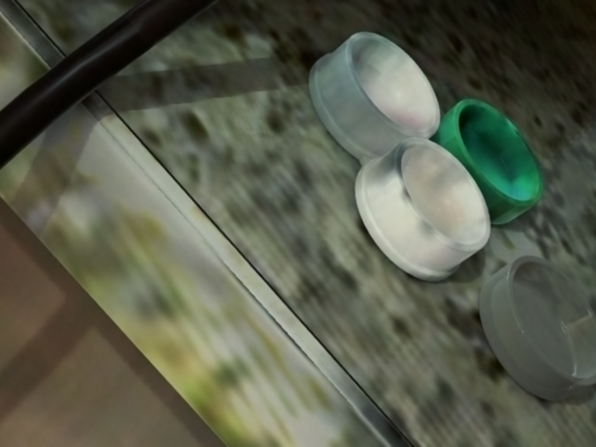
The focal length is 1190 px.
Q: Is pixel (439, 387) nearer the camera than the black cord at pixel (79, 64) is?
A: No.
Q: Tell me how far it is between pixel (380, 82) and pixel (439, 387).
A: About 7.9 centimeters.
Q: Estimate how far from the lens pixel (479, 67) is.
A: About 33.8 centimeters.
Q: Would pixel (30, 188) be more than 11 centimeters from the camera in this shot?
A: Yes.
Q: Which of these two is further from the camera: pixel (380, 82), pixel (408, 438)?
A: Pixel (380, 82).
